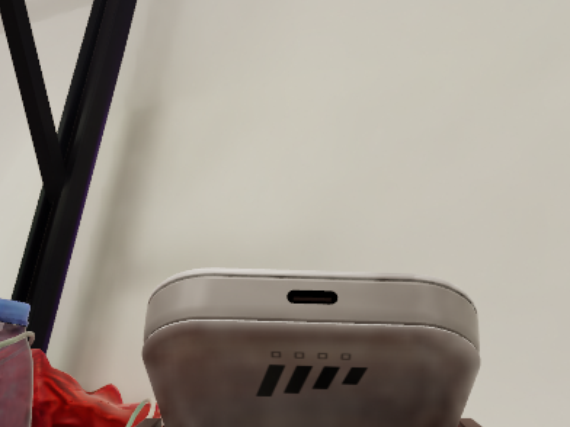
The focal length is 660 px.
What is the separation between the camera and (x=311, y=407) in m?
0.13

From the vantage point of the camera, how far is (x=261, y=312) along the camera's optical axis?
11.2cm

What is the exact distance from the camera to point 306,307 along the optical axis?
11.2 centimetres

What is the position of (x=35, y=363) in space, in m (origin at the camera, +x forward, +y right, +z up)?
(0.573, -0.212, -0.129)

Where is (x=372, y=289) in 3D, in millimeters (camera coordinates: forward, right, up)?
(114, 15, -13)

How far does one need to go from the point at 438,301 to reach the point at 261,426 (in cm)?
4.6

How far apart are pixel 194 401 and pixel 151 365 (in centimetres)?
1.3

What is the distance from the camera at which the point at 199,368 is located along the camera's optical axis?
0.386 feet

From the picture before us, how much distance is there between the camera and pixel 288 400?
4.91 inches

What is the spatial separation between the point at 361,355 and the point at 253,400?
2.6 cm

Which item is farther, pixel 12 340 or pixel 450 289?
pixel 12 340

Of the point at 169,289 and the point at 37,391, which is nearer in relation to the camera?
the point at 169,289

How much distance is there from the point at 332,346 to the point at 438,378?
0.83 inches

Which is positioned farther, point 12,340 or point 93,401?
point 93,401

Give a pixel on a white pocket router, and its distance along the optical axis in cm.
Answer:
(282, 365), 11.6 cm

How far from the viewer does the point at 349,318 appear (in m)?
0.11

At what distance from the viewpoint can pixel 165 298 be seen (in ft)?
0.39

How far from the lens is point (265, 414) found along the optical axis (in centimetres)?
12.9
